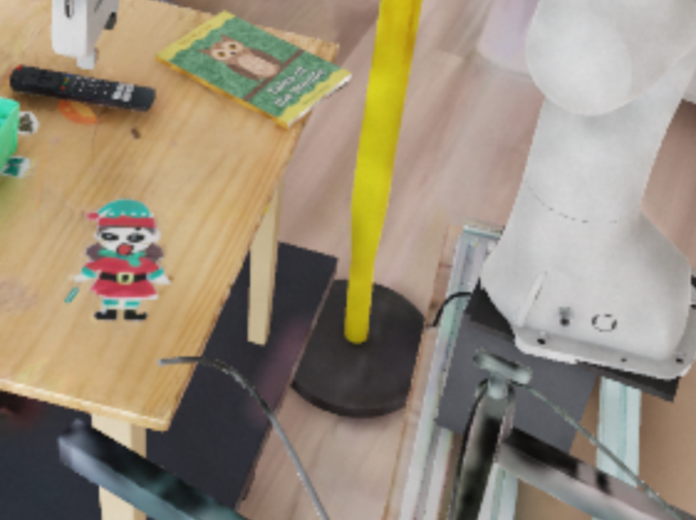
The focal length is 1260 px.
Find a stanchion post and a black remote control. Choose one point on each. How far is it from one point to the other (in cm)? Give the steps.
Stanchion post: at (343, 360), depth ≈ 234.7 cm
Black remote control: at (40, 82), depth ≈ 136.7 cm
Gap in the image plane ≈ 54.9 cm
Depth gap = 234.7 - 136.7 = 98.0 cm
Distance = √(gap in the image plane² + depth gap²) = √(54.9² + 98.0²) = 112.3 cm
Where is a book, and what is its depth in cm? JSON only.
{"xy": [258, 73], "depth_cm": 145.9}
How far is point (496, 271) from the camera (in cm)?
122.4
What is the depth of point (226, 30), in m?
1.515
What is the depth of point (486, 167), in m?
2.928
